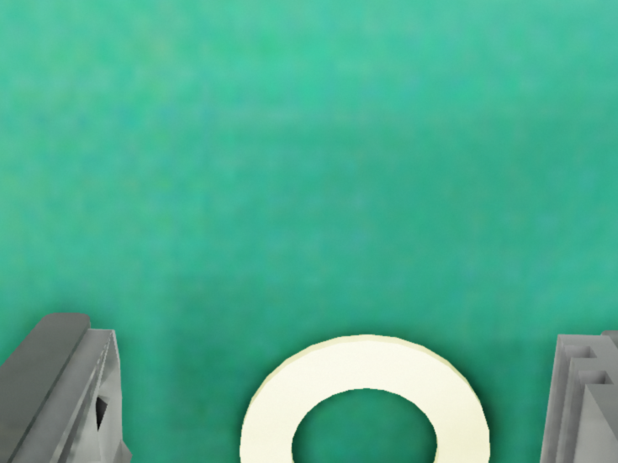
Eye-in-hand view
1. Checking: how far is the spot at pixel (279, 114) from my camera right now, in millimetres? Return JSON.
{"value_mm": 75}
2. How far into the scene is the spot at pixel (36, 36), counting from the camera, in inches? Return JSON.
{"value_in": 3}
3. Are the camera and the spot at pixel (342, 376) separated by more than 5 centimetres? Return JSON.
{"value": true}
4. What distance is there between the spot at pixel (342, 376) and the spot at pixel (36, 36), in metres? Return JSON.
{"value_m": 0.04}
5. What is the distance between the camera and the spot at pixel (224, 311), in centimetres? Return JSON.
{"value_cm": 8}
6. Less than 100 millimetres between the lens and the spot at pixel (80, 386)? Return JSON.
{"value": true}
